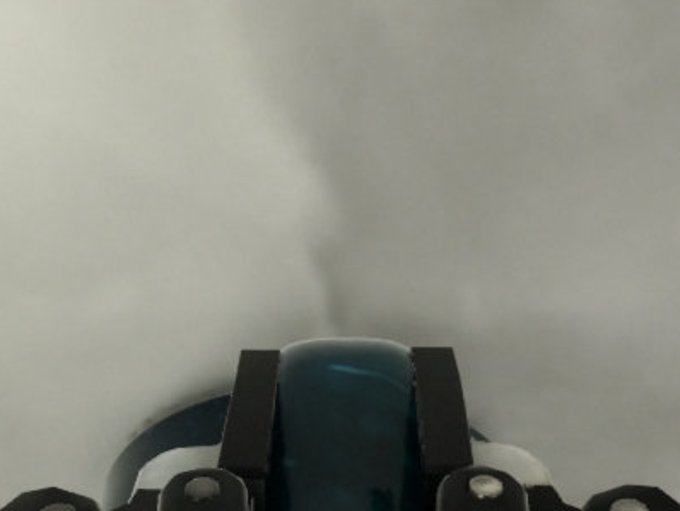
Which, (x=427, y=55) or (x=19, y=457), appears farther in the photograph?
(x=19, y=457)

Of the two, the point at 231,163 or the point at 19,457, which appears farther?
the point at 19,457

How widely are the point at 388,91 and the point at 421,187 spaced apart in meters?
0.02

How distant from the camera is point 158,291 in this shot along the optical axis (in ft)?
0.67

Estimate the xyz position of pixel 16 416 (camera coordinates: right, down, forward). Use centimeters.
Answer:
(-6.9, 3.4, 22.9)

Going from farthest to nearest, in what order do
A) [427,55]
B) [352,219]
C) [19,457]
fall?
[19,457] > [352,219] > [427,55]

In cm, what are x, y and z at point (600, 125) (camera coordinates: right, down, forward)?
(4.3, -2.1, 17.6)

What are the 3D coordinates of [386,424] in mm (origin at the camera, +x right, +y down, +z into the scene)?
(7, 26, 167)

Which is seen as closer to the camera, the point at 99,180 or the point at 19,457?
the point at 99,180

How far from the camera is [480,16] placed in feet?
0.53

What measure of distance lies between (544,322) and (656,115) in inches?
2.01

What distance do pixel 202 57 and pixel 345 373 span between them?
55mm

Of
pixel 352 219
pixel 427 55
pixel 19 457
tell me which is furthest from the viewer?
pixel 19 457

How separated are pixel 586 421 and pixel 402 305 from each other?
0.178 ft

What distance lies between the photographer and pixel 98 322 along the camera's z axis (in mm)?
209

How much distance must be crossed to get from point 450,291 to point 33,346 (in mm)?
83

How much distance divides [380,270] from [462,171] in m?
0.03

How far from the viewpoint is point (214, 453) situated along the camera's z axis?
162mm

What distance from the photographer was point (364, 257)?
0.647 ft

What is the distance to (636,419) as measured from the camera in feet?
0.75

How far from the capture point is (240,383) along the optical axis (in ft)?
0.57

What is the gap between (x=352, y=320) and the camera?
0.21m

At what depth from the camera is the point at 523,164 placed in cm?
18.2
